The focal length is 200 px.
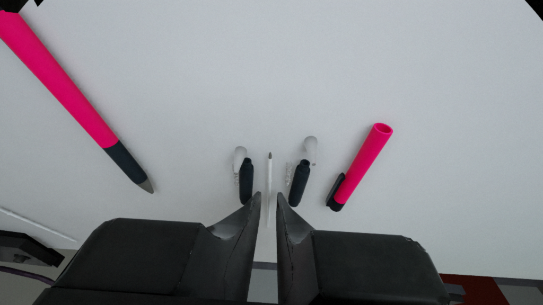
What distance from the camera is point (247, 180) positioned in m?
0.133

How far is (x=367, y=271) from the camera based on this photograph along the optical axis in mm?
31

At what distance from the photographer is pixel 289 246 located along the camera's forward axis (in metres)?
0.065

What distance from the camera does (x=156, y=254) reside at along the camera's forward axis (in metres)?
0.033

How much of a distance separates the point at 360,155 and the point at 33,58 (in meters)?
0.160

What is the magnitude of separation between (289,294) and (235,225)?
0.033m

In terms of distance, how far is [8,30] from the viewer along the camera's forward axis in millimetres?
75

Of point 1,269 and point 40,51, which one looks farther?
point 1,269

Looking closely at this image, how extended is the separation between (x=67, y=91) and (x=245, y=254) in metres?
0.114

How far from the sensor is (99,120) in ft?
0.358

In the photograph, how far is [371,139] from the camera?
0.345 feet

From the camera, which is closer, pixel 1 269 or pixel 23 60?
pixel 23 60

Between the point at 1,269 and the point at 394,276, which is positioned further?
the point at 1,269

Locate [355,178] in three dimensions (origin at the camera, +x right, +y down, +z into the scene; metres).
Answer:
(0.053, 0.016, 0.125)

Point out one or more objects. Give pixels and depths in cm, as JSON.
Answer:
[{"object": "pink pen barrel", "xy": [371, 151], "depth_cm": 10.8}]

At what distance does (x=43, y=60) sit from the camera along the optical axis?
0.277ft

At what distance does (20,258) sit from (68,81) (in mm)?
319

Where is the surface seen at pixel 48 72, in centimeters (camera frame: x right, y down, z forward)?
(-9.8, -3.5, 8.7)
